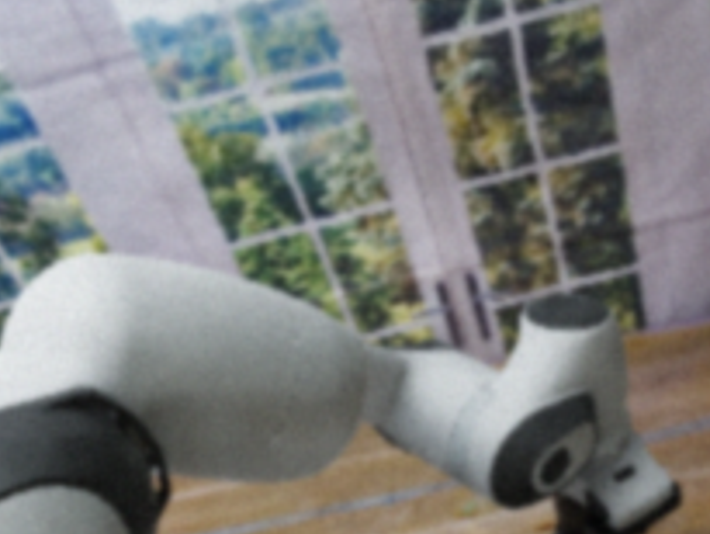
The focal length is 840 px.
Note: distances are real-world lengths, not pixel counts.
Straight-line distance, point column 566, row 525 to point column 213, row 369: eighteen inches.
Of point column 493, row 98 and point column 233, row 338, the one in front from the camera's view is point column 233, row 338.
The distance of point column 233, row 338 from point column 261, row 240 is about thirty-three inches.
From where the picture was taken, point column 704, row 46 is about forty-four inches away.
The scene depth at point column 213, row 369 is sixteen inches.
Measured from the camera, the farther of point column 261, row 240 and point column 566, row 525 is point column 261, row 240.
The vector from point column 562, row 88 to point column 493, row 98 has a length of four inches.
